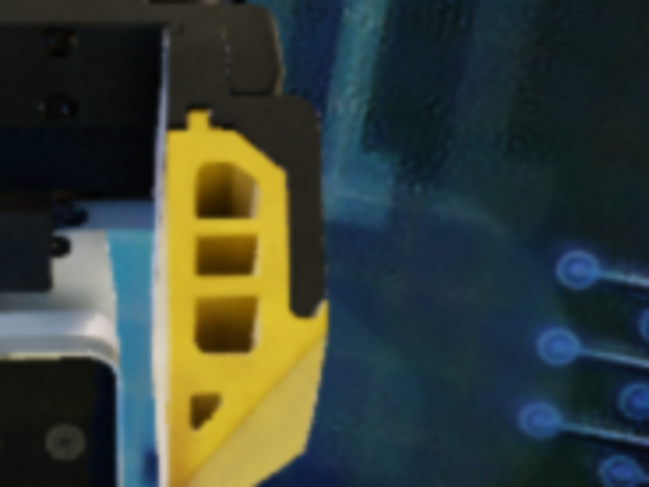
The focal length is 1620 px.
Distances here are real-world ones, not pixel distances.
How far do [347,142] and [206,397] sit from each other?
0.437m

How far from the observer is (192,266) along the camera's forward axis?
10.05 inches

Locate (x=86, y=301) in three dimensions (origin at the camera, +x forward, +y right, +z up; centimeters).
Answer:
(35.2, -5.2, -1.3)

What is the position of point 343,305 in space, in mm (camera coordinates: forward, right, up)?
(709, 8, -27)

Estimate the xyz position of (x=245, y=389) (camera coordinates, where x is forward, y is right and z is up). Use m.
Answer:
(0.249, -0.012, -0.022)

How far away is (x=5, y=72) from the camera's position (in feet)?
0.907

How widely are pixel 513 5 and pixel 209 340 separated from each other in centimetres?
41.6

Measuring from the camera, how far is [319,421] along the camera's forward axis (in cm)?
73.2

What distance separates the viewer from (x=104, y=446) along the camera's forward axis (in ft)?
1.113

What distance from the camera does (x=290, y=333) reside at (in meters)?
0.253

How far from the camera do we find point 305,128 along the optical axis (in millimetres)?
267

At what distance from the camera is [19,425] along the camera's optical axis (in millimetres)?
335

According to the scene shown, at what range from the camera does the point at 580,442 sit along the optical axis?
72.6 cm

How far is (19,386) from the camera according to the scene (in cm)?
33.1
